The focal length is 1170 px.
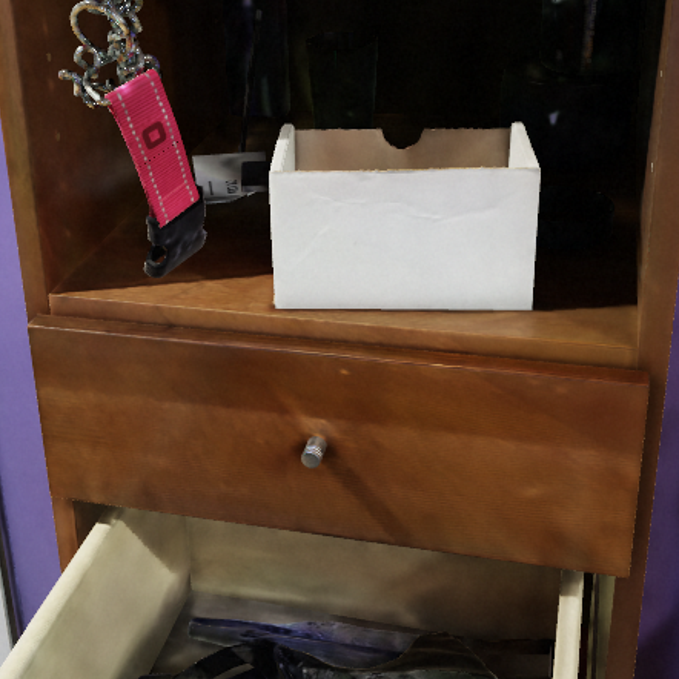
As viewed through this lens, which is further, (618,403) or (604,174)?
(604,174)

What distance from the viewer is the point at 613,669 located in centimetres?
71.9

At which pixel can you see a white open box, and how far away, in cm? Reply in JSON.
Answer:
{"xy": [349, 197], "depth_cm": 62.8}

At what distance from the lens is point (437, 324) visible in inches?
25.39

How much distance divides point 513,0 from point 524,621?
47.0cm

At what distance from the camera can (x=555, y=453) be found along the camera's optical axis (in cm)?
64.0

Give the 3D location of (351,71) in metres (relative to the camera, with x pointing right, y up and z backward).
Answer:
(0.009, 0.197, -0.849)

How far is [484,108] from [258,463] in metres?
0.414

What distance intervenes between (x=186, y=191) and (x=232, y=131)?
438 mm

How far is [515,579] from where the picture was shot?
2.777ft

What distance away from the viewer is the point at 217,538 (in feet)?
2.927

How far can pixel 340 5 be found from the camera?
3.103 ft

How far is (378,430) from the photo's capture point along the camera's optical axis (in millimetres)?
658

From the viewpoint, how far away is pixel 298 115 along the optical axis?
982 millimetres

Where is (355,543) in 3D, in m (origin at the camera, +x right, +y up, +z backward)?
(0.011, -0.147, -0.864)

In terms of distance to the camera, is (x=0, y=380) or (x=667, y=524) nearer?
(x=667, y=524)

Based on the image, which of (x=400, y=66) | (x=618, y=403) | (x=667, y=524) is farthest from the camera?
(x=667, y=524)

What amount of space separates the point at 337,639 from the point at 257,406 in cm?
27.5
